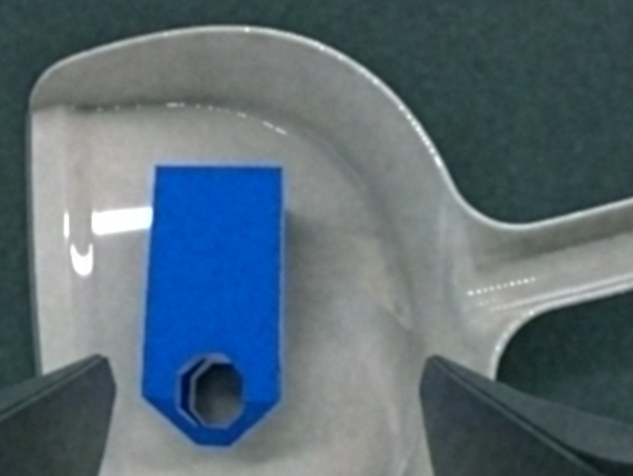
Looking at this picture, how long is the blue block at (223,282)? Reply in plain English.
9.5cm.
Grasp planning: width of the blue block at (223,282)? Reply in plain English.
Approximately 4.5cm.
